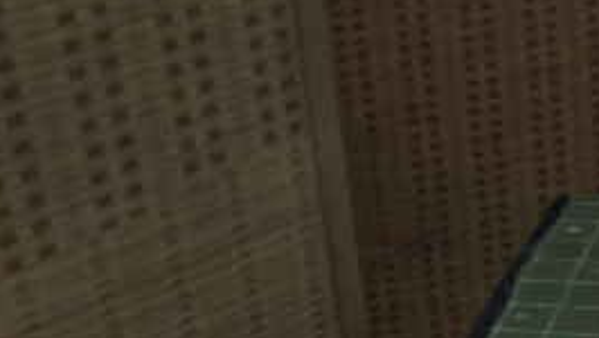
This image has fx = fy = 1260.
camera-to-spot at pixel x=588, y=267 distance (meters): 1.13
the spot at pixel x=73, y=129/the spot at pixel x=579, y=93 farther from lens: spot at pixel x=579, y=93
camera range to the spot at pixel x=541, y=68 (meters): 1.44
